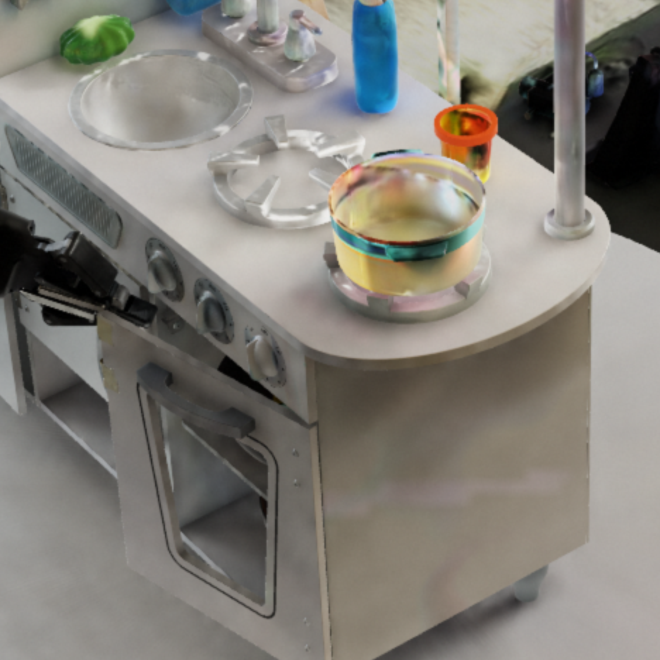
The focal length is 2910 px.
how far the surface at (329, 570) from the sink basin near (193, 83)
0.49 metres
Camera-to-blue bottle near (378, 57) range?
2.53 metres
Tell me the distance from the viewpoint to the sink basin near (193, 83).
2.67 metres
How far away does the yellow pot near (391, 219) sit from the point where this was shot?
2.39 metres
